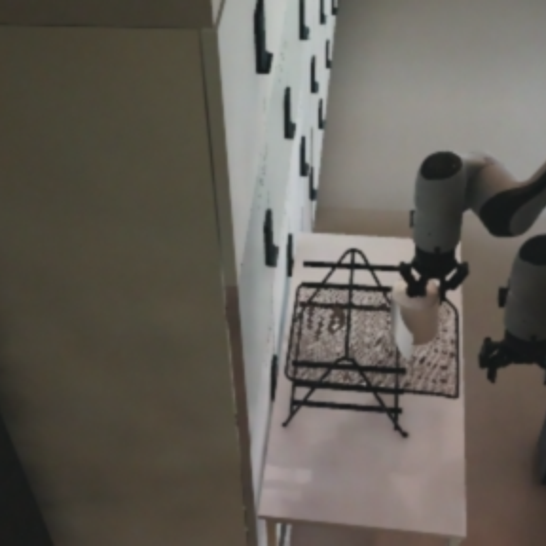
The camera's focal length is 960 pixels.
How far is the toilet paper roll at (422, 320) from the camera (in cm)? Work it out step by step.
Actual size ≈ 9.5 cm
Edges: (391, 320), (439, 320)
Size in the image = 439 - 391 = 48 px
Depth = focal length * actual size / size in the image = 960 * 9.5 / 48 = 190.0 cm
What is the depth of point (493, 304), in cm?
320.4
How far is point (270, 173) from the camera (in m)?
1.80
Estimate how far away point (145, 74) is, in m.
1.16
